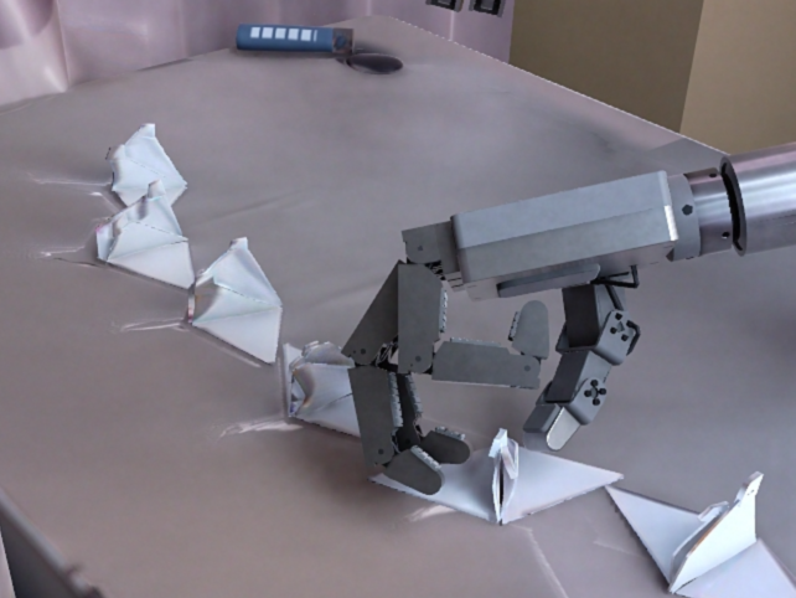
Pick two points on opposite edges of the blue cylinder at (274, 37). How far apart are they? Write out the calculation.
Actual size ≈ 10.2 cm
Edge pixels: (236, 36), (332, 39)
Size in the image = √((332 − 236)² + (39 − 36)²) = 96 px
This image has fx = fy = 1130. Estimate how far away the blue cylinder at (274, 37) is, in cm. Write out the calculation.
Depth = focal length × actual size / size in the image = 1130 × 10.2 / 96 = 120.1 cm
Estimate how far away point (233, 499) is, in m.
0.626
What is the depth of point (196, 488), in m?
0.634
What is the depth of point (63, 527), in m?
0.609
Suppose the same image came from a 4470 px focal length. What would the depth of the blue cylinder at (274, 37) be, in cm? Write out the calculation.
Depth = focal length × actual size / size in the image = 4470 × 10.2 / 96 = 474.9 cm
